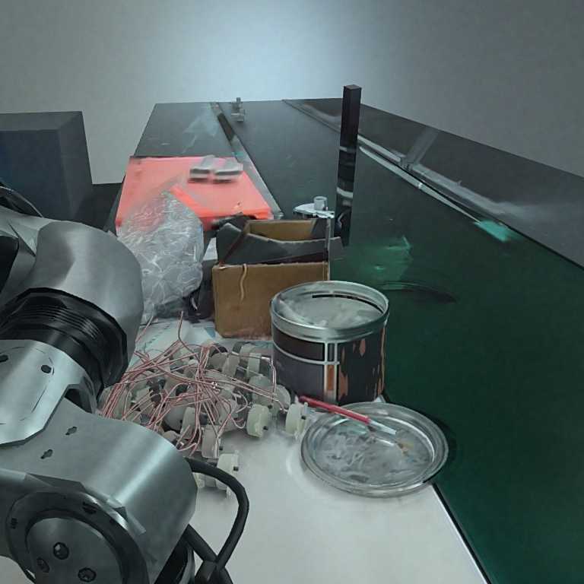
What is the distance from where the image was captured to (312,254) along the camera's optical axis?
73.9 cm

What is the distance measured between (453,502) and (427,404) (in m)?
0.152

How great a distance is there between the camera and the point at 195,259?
37.16 inches

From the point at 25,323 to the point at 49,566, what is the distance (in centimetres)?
10.9

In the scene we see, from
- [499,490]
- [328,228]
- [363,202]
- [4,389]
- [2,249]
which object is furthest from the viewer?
[363,202]

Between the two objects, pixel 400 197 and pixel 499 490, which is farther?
pixel 400 197

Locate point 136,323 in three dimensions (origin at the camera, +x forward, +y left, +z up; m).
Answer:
(0.315, 0.082, -0.017)

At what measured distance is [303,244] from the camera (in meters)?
0.848

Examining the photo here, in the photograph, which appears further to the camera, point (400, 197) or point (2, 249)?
point (400, 197)

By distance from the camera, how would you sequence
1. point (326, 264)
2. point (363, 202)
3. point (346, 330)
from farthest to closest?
point (363, 202) > point (326, 264) > point (346, 330)

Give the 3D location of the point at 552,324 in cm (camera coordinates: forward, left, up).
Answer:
(83.7, -36.8, -4.6)

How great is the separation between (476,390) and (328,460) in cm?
21.9

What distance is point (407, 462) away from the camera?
0.557 m

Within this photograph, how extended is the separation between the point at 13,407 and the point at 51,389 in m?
0.019

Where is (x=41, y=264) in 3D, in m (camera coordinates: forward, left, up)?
(0.305, 0.129, 0.014)

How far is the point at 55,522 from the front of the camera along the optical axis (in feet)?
0.652

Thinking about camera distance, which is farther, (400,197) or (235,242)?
(400,197)

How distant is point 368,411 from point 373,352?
0.062 meters

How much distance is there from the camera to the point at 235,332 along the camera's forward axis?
79.0cm

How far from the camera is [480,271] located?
103.0 cm

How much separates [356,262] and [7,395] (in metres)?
0.894

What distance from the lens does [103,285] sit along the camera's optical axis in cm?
30.6

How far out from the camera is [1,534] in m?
0.212
